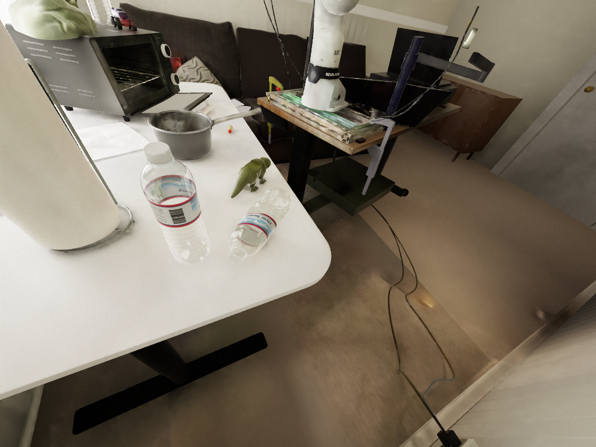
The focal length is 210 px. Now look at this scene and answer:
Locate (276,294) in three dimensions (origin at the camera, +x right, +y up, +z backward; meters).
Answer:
(-0.035, -0.117, -0.351)

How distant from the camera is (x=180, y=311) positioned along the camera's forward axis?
1.024 feet

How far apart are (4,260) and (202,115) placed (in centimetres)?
49.7

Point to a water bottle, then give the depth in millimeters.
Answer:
[191, 238], 323 millimeters

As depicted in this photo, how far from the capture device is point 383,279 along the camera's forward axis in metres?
1.302

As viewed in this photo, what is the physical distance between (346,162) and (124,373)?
5.824 feet

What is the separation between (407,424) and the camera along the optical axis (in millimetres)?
840

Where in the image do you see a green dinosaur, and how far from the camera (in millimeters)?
[249, 171], 492 millimeters

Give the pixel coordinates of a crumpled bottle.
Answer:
(268, 220)

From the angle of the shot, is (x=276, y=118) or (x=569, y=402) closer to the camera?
(x=569, y=402)

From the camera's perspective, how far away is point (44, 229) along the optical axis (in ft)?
0.990

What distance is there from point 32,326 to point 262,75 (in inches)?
91.40

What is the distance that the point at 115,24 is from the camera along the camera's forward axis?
685 millimetres

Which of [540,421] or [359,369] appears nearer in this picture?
[540,421]

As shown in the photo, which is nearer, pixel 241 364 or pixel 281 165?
pixel 241 364

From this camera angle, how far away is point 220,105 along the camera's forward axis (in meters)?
0.910

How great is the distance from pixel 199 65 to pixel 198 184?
5.716 feet

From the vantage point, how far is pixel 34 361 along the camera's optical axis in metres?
0.250

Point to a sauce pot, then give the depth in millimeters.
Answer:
(196, 132), 537 millimeters

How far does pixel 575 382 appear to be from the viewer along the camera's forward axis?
671 millimetres

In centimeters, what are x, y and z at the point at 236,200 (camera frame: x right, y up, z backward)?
(-14.4, 5.4, -49.9)

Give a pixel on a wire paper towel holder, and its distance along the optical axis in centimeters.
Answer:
(49, 91), 28.8 centimeters
